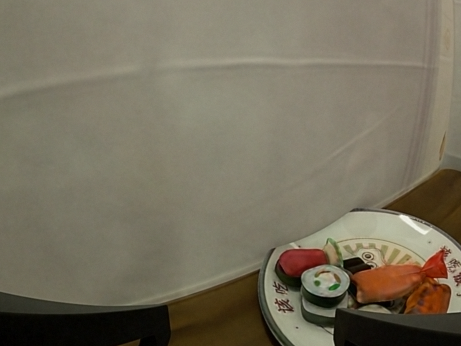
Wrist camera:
| TCP proximity winner the spot at (440,294) vs the sushi roll at (334,282) | The sushi roll at (334,282). |
| the shrimp sushi at (382,291) separation from fingertips | 0.122 meters. |
| forward reach from fingertips to the spot at (412,253) | 0.140 meters. |
